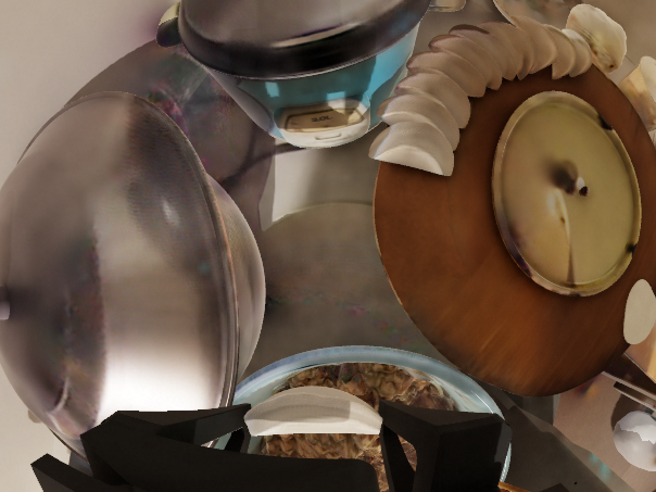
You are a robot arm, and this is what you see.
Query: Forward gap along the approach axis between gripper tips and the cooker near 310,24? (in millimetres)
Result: Roughly 41 millimetres ahead of the tips.
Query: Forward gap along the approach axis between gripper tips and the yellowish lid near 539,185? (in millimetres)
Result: Roughly 104 millimetres ahead of the tips.
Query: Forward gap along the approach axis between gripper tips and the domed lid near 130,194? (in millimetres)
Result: Roughly 15 millimetres ahead of the tips.
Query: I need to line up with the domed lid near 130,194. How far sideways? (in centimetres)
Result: 10.7 centimetres left to line up with the domed lid near 130,194.
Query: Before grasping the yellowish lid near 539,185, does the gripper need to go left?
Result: no
